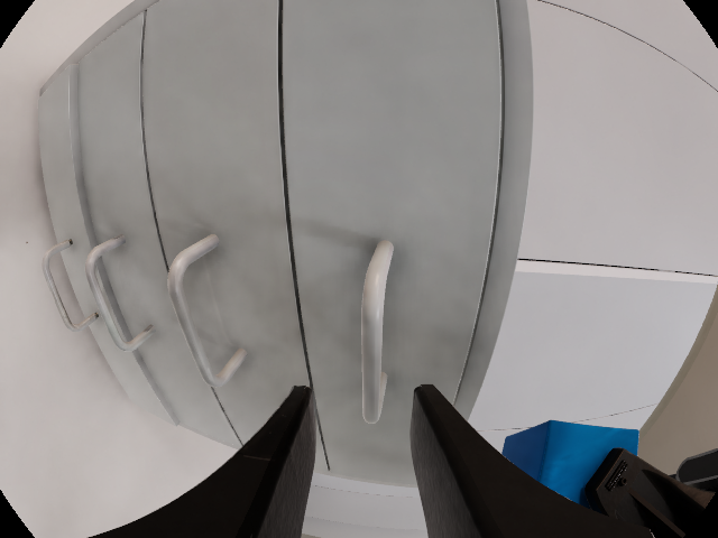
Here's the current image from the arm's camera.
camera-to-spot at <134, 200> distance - 11.6 centimetres
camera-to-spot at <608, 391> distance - 44.6 centimetres
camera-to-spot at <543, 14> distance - 23.3 centimetres
